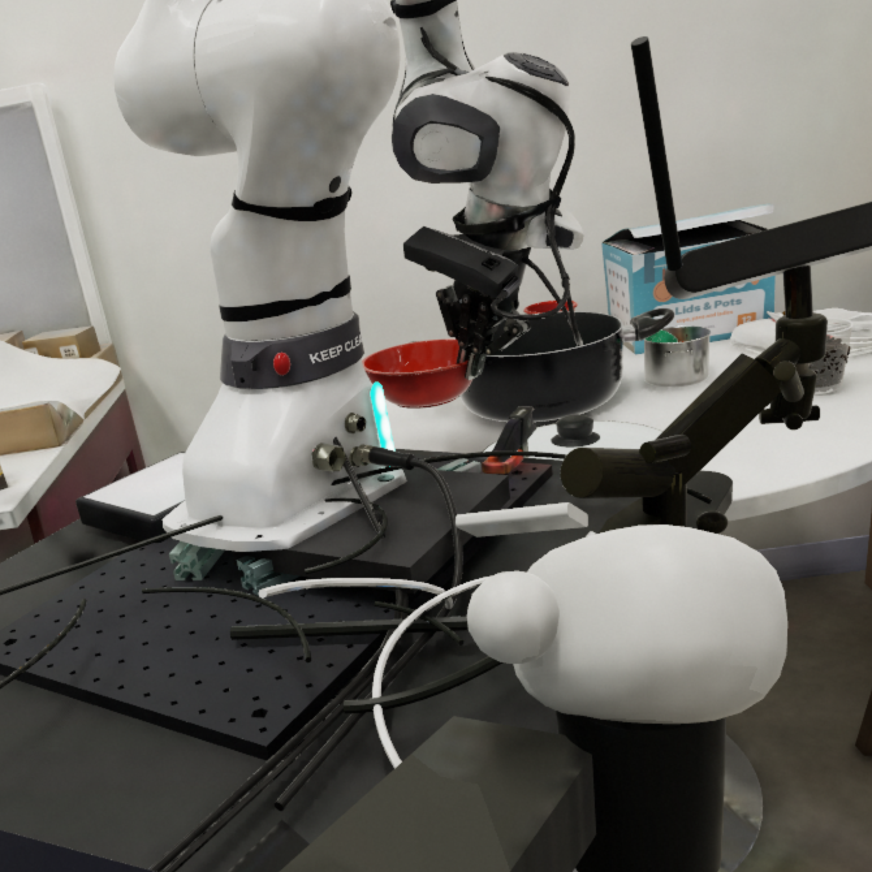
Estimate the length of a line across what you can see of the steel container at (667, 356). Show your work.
Real size ≈ 8.9 cm
Edge pixels: (644, 356), (708, 356)
Apparent size = 708 - 644 = 64 px
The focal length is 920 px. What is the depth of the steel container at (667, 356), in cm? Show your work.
Distance from the camera = focal length * real size / apparent size = 920 * 8.9 / 64 = 127.9 cm
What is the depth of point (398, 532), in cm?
70.8
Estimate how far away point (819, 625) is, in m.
2.045
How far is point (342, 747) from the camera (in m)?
0.565
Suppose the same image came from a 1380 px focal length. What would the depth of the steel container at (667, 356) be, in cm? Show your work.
Distance from the camera = focal length * real size / apparent size = 1380 * 8.9 / 64 = 191.9 cm
